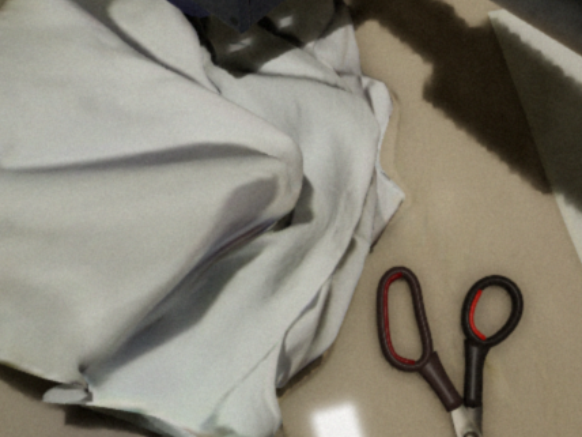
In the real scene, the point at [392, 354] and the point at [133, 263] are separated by 20.3 cm, point to point.
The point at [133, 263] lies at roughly 43.7 cm from the camera.
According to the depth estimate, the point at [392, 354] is 57.8 cm from the camera.
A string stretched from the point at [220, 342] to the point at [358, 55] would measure 23.7 cm.
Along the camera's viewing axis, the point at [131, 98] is 45.0 cm out.
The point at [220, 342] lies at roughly 46.8 cm from the camera.
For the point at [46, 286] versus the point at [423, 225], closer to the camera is the point at [46, 286].
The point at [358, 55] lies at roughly 61.8 cm from the camera.
